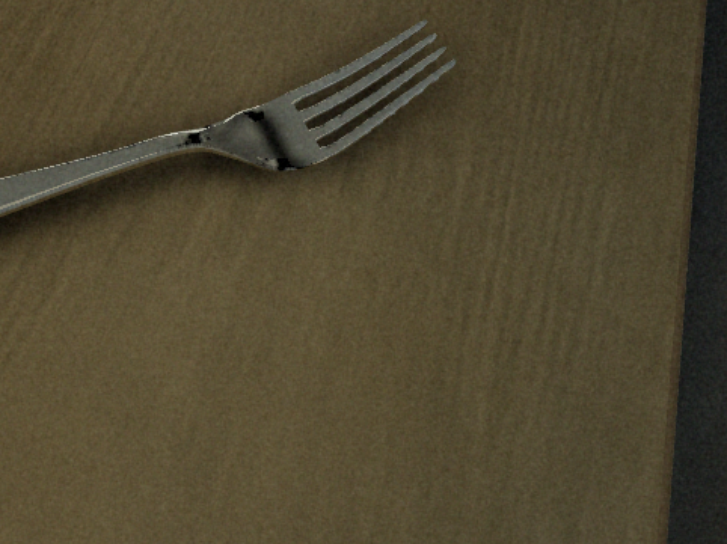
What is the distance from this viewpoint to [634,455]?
0.249 meters

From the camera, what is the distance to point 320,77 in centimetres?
30.8

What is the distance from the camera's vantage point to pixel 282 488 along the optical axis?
231 mm

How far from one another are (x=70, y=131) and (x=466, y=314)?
11.6 centimetres

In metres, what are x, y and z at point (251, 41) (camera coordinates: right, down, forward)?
(-0.033, -0.068, 0.313)

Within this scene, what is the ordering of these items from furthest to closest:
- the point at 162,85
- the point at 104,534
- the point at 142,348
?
the point at 162,85
the point at 142,348
the point at 104,534

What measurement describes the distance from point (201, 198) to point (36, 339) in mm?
58

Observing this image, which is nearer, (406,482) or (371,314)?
(406,482)

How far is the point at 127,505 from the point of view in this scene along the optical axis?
22.4 cm

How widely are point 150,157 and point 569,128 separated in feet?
0.403

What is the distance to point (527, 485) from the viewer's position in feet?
0.788

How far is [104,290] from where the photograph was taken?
255 mm

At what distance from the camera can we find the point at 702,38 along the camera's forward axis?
34.3 cm

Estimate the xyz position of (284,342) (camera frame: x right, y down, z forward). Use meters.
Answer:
(-0.019, 0.017, 0.253)

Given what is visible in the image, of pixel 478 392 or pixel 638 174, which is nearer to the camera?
pixel 478 392

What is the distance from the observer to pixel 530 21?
33.6 centimetres

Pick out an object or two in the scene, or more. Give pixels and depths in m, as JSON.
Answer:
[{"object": "metal fork", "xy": [284, 133], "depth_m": 0.290}]

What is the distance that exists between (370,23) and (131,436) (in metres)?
0.154
